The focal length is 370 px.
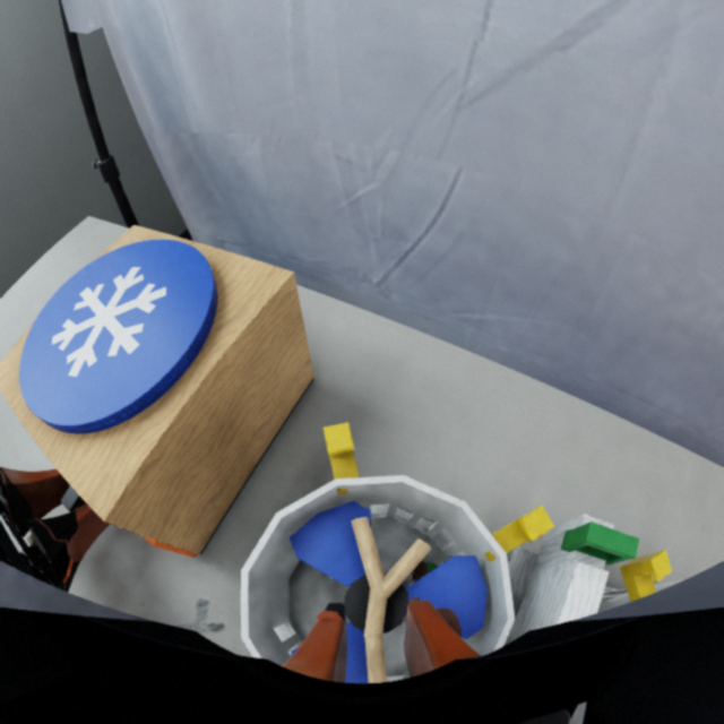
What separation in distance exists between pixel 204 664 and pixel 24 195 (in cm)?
148.9

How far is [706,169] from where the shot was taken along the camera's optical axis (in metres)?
0.16

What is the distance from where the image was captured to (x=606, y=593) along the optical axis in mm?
188

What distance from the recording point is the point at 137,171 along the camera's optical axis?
119.3 centimetres

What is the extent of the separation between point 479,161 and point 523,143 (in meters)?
0.04

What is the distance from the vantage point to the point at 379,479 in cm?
16.6

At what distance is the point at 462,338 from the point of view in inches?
17.05

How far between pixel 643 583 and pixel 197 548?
0.917ft

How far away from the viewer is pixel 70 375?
0.543 feet

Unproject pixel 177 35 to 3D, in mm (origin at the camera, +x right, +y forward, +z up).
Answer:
(-199, 255, 352)

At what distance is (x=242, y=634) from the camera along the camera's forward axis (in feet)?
0.41

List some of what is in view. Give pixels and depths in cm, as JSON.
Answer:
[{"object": "cover", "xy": [118, 350], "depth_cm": 17.5}, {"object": "cabinet", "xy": [253, 376], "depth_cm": 22.2}, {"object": "forked twig", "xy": [375, 658], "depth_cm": 12.5}]

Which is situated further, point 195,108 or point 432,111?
point 195,108

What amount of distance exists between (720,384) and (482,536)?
350 mm

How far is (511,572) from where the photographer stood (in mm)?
176

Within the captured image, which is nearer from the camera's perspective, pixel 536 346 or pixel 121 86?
pixel 536 346

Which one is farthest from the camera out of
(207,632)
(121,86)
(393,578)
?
(121,86)

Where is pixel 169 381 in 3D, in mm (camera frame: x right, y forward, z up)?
(-97, 170, -10)
